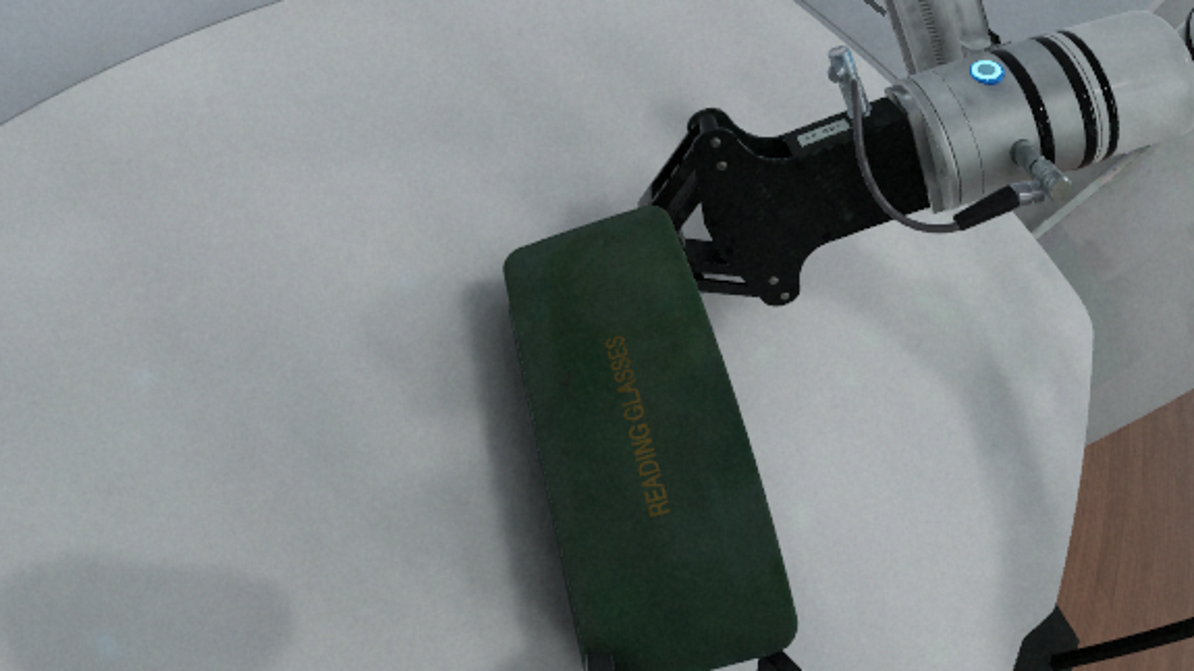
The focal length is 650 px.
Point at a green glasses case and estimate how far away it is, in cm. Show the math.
Position in the image: (661, 455)
Endpoints: (540, 470), (742, 423)
Size in the image = √((742 − 540)² + (470 − 423)²) = 207 px
Physical size ≈ 6.6 cm
Distance = focal length × physical size / size in the image = 650 × 6.6 / 207 = 20.7 cm
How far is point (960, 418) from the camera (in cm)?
33.8
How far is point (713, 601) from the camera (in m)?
0.181
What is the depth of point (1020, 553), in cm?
31.3
